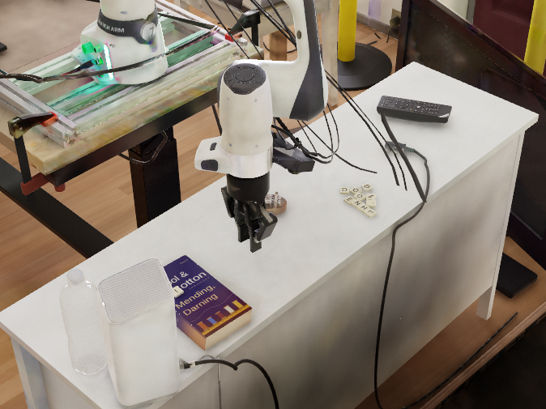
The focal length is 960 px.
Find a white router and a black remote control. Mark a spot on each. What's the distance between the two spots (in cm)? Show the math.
White router: pixel (141, 318), depth ≈ 140.8 cm
Black remote control: pixel (432, 114), depth ≈ 213.3 cm
Offset in the image plane ≈ 65.8 cm
Depth offset = 213.3 − 140.8 = 72.5 cm
Total distance = √(offset in the image plane² + depth offset²) = √(65.8² + 72.5²) = 97.9 cm
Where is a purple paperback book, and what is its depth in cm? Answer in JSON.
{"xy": [208, 303], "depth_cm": 166.7}
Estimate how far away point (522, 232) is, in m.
2.67
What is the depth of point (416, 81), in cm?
230.4
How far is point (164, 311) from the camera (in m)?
1.42
